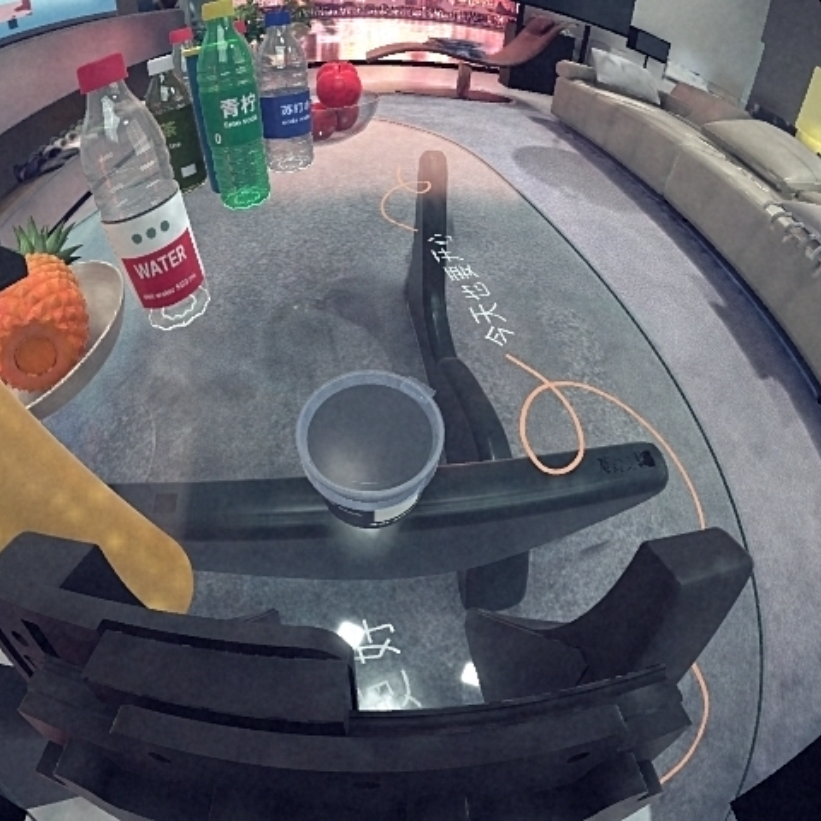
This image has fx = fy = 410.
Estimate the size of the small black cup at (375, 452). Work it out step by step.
Actual size: about 8.1 cm
Endpoints: (350, 372), (397, 521)
Apparent size = sqrt((397 - 350)^2 + (521 - 372)^2) = 156 px
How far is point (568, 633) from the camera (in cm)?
7.1
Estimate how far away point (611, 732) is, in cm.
2.5
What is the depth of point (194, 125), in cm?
40.3
